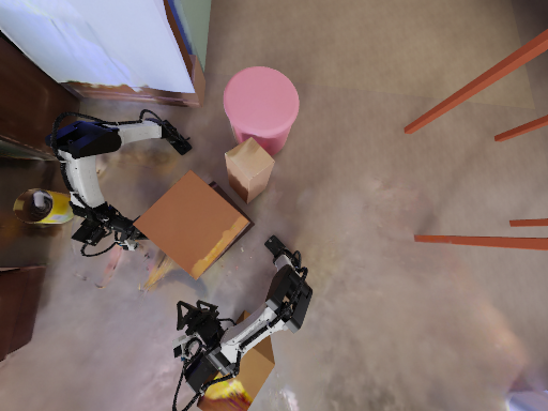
What distance is there between the brown box near x=183, y=225 and the spot at pixel x=309, y=45? (Unit: mm) Leave out the unit.
1264
what depth is the yellow cylindrical container near x=46, y=207 at
(Unit: mm) Leave out the unit.
684
Work out how far the pink stool near x=275, y=99 is from the yellow cylindrical container near x=46, y=207. (Unit: mm) Leave out the unit.
1038
